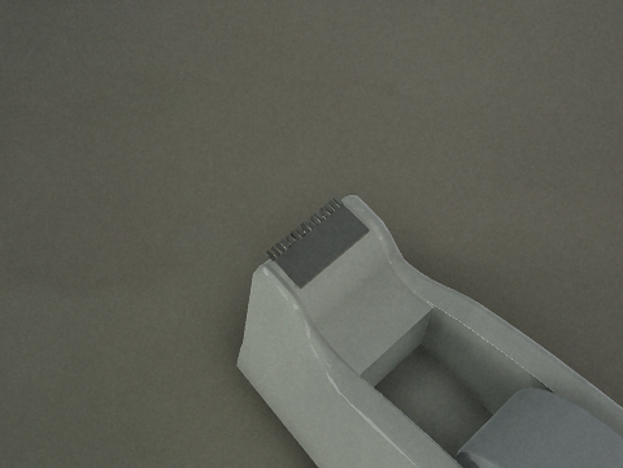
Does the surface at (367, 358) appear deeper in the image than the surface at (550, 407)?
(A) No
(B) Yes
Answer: (B)
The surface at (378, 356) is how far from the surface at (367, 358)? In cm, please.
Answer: 0.2 cm.
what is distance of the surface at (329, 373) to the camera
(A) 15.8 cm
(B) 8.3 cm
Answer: (A)
